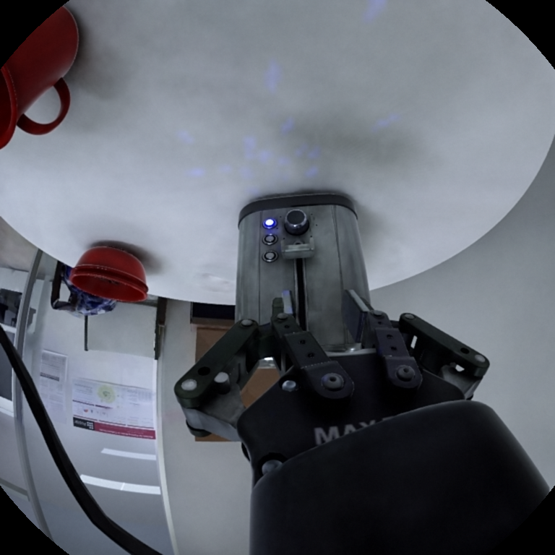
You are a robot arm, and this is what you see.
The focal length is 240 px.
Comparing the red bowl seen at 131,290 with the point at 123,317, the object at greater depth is the point at 123,317.
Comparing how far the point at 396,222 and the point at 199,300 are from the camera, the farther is the point at 199,300.
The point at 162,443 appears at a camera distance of 103 centimetres.
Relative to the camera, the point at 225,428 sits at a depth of 7 centimetres.
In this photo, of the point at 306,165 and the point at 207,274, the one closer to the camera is the point at 306,165.
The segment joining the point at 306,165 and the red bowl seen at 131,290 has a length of 43 centimetres.
